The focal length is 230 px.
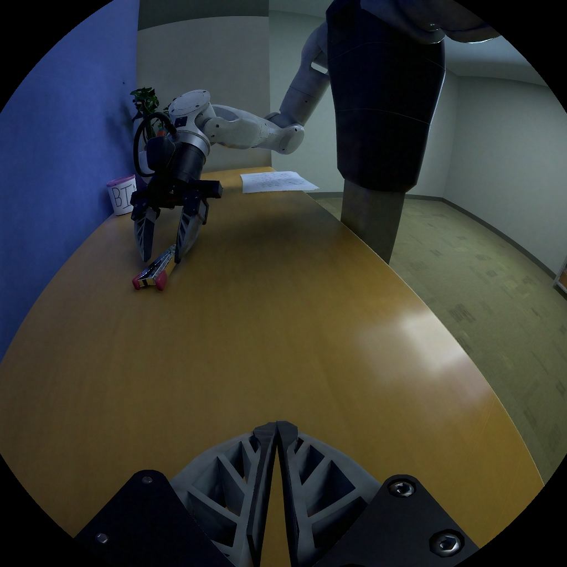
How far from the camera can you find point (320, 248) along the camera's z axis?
0.323m

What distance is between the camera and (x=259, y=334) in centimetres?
19.8

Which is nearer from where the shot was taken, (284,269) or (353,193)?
(284,269)

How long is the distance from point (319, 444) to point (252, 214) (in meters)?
0.427

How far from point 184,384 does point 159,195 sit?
258 mm

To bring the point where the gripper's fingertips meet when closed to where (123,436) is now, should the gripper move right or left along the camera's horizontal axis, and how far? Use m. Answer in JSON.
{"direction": "left", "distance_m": 0.115}

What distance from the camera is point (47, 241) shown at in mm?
256

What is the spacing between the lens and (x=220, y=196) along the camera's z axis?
0.284m

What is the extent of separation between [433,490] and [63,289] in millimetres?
498

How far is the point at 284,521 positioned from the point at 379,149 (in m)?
0.436

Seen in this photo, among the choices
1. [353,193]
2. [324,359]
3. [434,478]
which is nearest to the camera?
[434,478]

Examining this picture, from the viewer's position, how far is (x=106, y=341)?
0.588 ft

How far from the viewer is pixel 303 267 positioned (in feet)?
0.930

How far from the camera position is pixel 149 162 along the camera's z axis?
216mm

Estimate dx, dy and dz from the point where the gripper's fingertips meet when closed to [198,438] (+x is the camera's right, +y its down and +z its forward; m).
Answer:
(-0.055, 0.037, 0.037)

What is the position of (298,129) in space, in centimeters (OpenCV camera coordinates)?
(3.9, -40.4, 50.4)

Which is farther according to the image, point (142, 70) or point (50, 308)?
point (142, 70)

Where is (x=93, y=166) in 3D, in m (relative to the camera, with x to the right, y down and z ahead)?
(-0.508, -0.314, 0.402)

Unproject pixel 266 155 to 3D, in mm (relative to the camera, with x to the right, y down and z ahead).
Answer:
(-77, -580, 923)

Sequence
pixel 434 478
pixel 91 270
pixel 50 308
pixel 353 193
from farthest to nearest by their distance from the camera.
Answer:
1. pixel 353 193
2. pixel 91 270
3. pixel 50 308
4. pixel 434 478

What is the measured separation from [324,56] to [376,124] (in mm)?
299

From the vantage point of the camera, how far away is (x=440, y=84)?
20.6 centimetres

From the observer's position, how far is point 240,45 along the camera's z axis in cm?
58.4

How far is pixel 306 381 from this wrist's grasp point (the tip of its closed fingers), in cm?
7.9

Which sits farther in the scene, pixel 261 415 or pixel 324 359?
pixel 324 359

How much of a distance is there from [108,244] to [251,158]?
30.10 inches

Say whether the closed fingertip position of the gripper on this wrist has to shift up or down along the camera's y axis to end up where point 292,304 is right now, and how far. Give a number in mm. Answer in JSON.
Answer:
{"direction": "up", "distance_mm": 47}
